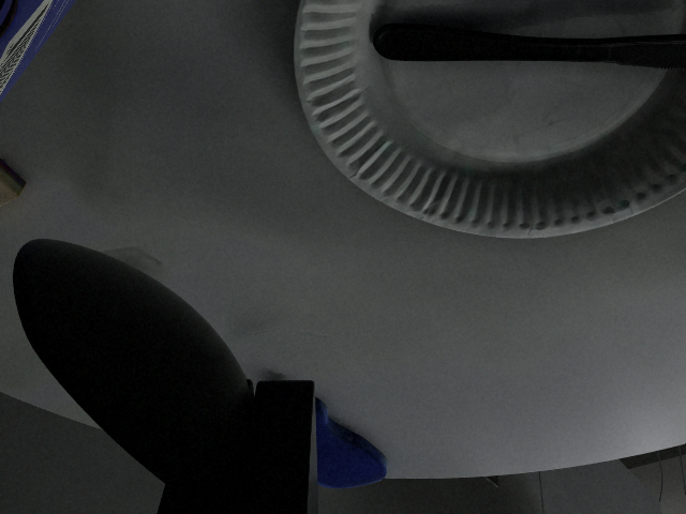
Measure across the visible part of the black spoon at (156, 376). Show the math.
Physical span ≈ 2.9 cm
Endpoints: (19, 250), (246, 459)
Span in pixels = √((246 − 19)² + (459 − 250)²) = 309 px
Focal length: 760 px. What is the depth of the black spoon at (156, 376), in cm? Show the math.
Depth = focal length × physical span / span in pixels = 760 × 2.9 / 309 = 7.1 cm
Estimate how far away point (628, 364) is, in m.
0.532
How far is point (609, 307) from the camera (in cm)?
49.2
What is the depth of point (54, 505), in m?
0.882
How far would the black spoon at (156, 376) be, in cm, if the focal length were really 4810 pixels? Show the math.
Depth = focal length × physical span / span in pixels = 4810 × 2.9 / 309 = 45.1 cm
